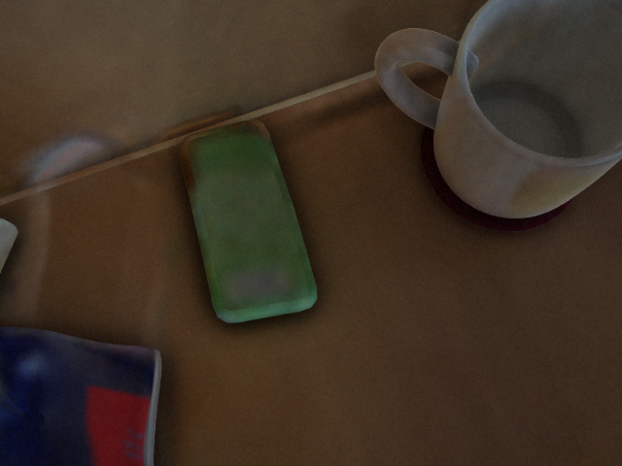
Give the depth of the green rounded block at (x=274, y=260) relative to the camera.
Answer:
Around 0.375 meters
is the point at (x=100, y=390) nearer to camera compared to the point at (x=362, y=176)
Answer:
Yes
Tell me how far into the scene the point at (x=605, y=262) sits, measured from the camera.
Answer:
Around 0.401 meters
i need the depth for the point at (x=608, y=406)
Answer:
Around 0.378 meters
How far does the point at (x=144, y=248) lie from the point of view of this shot?
Answer:
Around 0.385 meters
How far off is the point at (x=131, y=309) from whoever took this picture?
Answer:
Around 0.375 meters
Are the camera and the point at (x=395, y=177) separated by more than 0.3 meters?
Answer:
Yes
